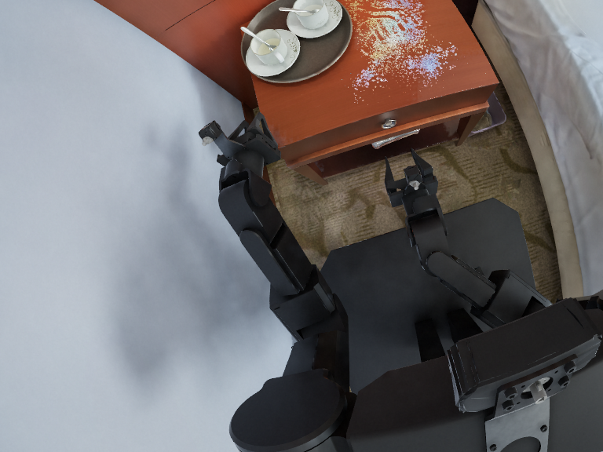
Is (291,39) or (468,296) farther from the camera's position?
(291,39)

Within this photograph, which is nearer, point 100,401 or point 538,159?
point 100,401

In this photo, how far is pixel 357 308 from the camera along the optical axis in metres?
0.813

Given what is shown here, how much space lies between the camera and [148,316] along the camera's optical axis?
1.488ft

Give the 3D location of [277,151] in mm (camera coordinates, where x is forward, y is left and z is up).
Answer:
(506, 41, 129)

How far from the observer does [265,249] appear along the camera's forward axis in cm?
47.6

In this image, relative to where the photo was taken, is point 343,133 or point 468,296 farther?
point 343,133

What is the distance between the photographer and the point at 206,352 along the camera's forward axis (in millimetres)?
563

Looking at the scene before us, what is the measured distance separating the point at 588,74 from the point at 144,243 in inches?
39.56

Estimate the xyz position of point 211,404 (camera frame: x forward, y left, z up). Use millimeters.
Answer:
(518, 182, -361)

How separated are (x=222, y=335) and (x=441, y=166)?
885mm

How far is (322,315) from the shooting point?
21.68 inches

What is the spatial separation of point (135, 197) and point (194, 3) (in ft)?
1.617

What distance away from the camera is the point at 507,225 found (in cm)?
68.9

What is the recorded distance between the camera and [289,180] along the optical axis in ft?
3.771

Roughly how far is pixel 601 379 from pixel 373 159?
0.891 m

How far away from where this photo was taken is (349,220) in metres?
1.078
